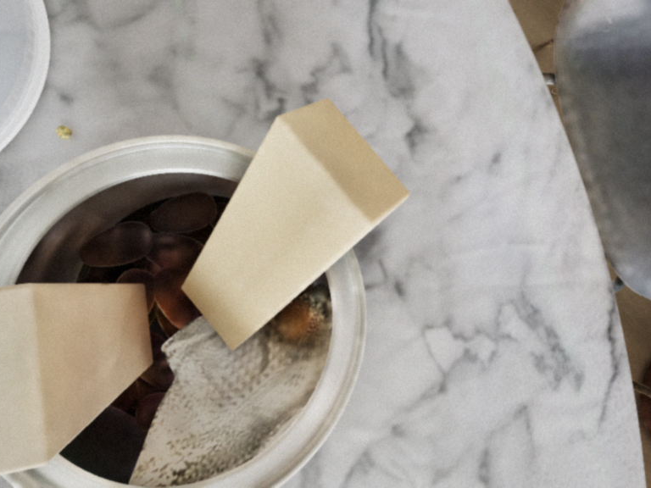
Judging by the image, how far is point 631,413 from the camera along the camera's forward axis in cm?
18.9

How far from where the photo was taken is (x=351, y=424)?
6.38 inches

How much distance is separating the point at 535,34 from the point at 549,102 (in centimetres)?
112.2

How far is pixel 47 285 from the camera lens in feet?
0.214

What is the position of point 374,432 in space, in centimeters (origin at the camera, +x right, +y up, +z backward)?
(1.9, -7.3, -16.4)

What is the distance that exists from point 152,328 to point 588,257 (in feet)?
0.617

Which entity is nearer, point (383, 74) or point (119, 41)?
point (119, 41)

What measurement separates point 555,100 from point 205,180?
1.211 meters

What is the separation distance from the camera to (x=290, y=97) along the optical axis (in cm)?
16.9

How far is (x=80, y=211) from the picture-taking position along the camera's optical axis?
0.116 meters

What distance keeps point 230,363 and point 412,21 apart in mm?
159

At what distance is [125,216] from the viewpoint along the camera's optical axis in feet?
0.488

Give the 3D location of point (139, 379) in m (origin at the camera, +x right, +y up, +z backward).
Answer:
(-0.060, -0.043, -0.138)

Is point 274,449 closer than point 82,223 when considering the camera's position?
Yes

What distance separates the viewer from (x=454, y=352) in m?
0.174

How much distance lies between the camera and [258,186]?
0.082 meters

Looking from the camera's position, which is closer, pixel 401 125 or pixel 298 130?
pixel 298 130
